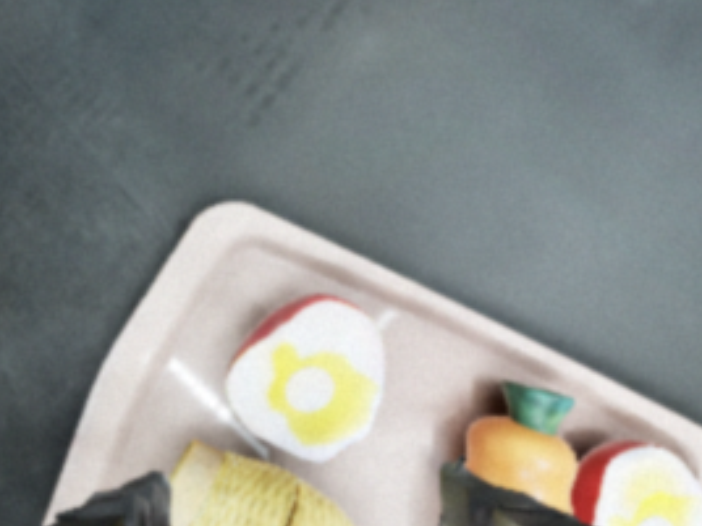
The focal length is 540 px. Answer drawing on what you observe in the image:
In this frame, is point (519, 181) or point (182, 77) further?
point (519, 181)

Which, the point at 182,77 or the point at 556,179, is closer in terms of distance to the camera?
the point at 182,77

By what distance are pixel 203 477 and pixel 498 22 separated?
0.614ft

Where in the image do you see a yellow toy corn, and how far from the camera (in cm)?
[229,490], 17.8 cm

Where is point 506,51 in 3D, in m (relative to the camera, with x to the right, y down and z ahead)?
(0.056, -0.079, 0.197)

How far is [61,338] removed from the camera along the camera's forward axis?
0.193 metres

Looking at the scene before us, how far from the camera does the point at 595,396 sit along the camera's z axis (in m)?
0.212

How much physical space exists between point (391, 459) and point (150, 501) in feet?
0.379

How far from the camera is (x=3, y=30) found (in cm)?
17.2

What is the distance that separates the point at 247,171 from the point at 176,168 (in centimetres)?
2.6

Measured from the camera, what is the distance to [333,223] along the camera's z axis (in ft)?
0.655

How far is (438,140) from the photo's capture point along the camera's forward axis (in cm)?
20.0

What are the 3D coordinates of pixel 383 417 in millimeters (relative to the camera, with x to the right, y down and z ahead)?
(10, 55, 211)

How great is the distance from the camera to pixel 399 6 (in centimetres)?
19.0

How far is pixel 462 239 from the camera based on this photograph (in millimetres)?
207

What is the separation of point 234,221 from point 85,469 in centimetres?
10.1

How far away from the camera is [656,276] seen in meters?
0.219
